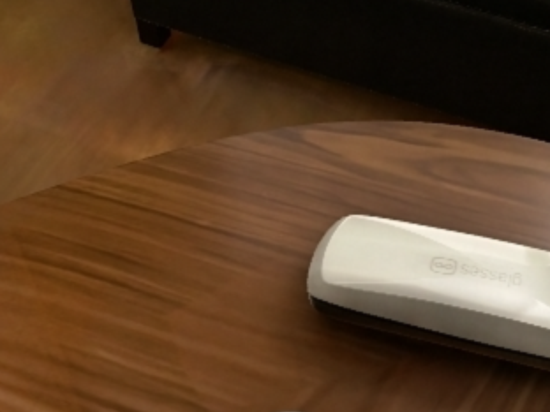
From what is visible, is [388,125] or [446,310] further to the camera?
[388,125]

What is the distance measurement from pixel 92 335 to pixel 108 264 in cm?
4.4

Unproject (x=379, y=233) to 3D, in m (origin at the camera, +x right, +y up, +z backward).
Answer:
(0.051, -0.013, -0.402)

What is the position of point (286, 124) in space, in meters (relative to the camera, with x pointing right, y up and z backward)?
(0.026, 0.183, -1.870)

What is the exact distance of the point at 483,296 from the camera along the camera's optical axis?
1.196 ft

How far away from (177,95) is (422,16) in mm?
605

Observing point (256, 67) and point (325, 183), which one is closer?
point (325, 183)

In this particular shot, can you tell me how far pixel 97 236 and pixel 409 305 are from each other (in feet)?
0.574

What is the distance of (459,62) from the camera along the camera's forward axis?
1662mm

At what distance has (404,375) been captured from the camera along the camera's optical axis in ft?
1.241

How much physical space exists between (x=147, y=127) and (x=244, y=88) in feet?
0.816

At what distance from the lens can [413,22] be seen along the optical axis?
5.376 feet

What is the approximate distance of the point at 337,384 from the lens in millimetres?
376

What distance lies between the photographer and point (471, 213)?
44.6cm

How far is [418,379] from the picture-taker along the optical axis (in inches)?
14.83

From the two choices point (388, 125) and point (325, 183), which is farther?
point (388, 125)

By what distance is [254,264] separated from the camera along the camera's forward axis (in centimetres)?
42.6
